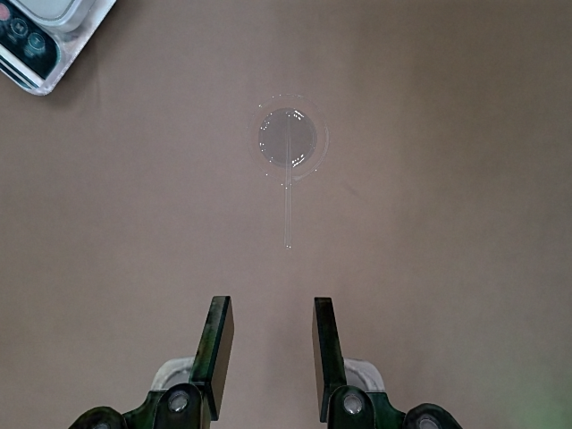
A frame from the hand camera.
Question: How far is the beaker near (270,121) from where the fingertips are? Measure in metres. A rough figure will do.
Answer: 0.16 metres

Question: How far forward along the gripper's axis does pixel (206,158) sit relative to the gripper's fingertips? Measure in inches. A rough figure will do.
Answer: 7 inches

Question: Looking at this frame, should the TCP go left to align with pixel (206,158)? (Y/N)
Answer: Y

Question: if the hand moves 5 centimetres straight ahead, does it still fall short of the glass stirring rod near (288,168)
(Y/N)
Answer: Y

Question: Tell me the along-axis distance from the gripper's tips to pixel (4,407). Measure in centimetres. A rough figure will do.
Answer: 10 centimetres

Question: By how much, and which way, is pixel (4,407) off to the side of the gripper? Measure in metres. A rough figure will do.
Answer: 0.32 metres left

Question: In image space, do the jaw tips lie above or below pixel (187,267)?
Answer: below

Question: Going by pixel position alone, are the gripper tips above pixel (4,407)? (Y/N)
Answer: Y

